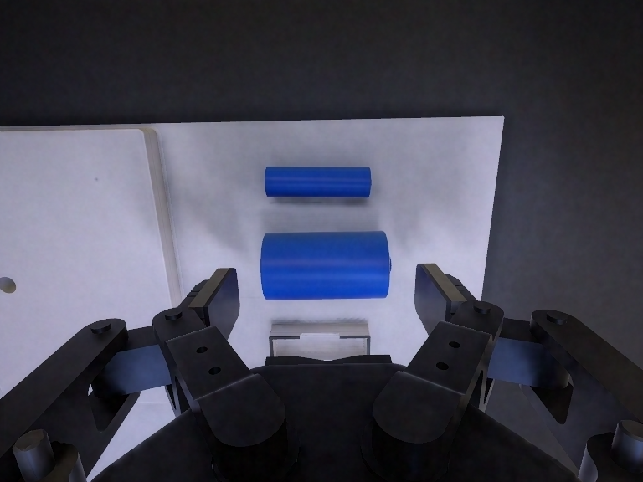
* **far object the large blue cylinder at pixel column 336, row 277 vs the point at column 233, row 219:** The point at column 233, row 219.
* **the thin blue rod at pixel column 360, row 179 range from camera:** 16.3 cm.
* **Euclidean distance the large blue cylinder at pixel column 336, row 277 to the thin blue rod at pixel column 360, row 179:** 4.6 cm.
* **depth separation the point at column 206, row 310 to the point at column 323, row 64:** 5.4 cm.
